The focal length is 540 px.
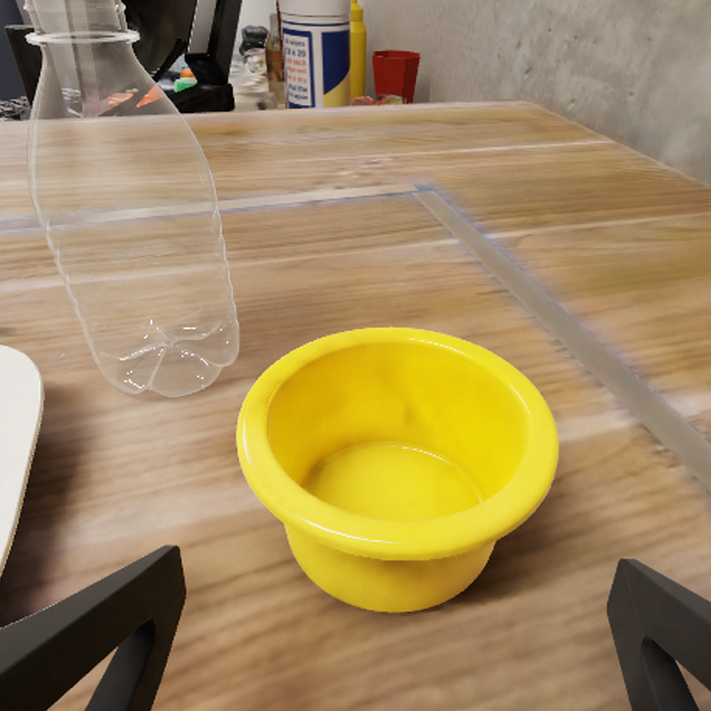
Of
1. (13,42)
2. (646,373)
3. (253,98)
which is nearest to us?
(646,373)

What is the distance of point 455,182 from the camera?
43.1cm

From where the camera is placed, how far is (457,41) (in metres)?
0.835

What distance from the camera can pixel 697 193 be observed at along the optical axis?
41.9 cm

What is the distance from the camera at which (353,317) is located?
272 millimetres

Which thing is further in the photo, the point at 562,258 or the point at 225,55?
the point at 225,55

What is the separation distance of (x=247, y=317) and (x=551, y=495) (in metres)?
0.166

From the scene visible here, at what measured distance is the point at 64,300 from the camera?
0.932 feet

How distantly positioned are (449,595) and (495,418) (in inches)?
2.12

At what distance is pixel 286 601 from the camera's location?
149 mm

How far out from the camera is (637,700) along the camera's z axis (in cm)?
8.9

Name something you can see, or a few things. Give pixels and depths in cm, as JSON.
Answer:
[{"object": "red cup", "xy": [402, 67], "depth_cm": 87.9}, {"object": "wipes canister", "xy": [306, 52], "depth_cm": 84.2}]

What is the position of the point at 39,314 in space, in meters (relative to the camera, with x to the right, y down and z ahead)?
(-0.154, -0.019, 0.273)

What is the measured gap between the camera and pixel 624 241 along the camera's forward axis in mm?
347

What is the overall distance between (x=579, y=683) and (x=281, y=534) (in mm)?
95

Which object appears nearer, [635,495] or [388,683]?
[388,683]

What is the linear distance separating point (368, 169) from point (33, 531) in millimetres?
367

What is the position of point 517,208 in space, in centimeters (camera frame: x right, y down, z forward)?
(11.7, -10.3, 39.0)
